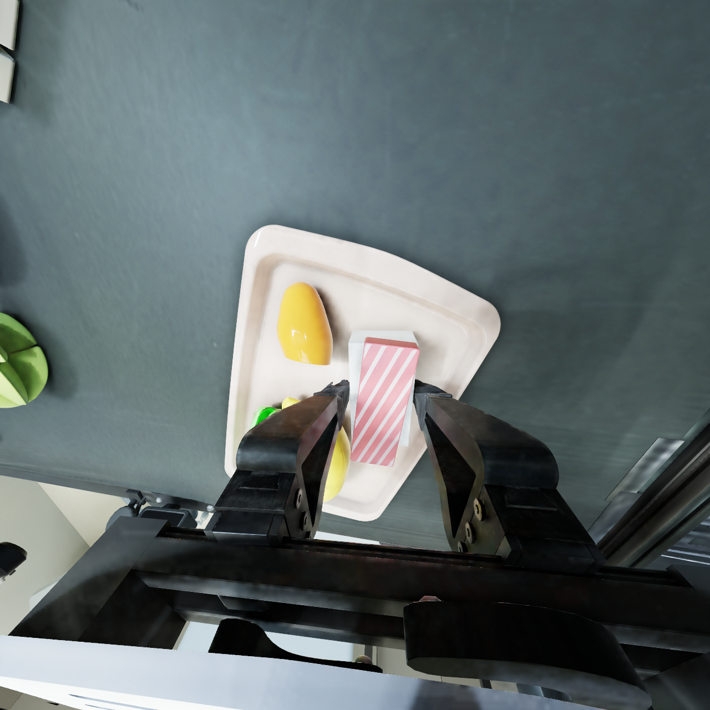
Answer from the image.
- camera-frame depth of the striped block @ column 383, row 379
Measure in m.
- 0.108 m.
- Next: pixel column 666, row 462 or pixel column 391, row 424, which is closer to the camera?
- Pixel column 391, row 424.
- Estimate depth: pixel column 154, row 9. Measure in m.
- 0.096 m.
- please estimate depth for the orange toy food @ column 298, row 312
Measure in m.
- 0.117 m.
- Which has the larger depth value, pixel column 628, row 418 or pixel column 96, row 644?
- Pixel column 628, row 418.
